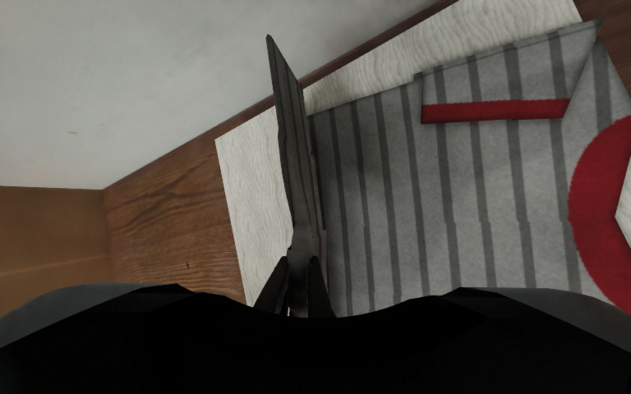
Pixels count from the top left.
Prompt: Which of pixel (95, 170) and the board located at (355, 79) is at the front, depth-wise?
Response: board located at (355, 79)

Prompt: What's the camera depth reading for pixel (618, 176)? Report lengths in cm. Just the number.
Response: 15.8

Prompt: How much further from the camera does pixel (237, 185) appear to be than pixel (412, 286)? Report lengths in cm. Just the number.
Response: 10.8

